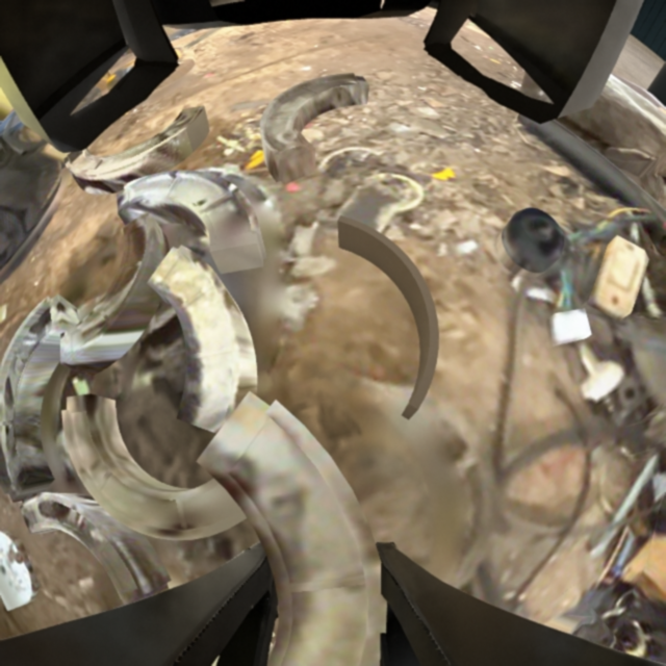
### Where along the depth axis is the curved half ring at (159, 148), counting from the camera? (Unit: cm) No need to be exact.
The camera is 20 cm from the curved half ring at (159, 148).

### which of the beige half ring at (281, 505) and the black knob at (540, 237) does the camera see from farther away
Probably the black knob.

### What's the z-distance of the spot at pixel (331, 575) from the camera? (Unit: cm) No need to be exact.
Close to 7 cm.

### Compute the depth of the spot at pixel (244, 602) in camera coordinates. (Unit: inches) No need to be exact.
I'd estimate 2 in.

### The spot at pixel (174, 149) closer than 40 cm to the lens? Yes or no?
Yes

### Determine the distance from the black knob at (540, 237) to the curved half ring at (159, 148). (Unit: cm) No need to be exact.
Approximately 25 cm.

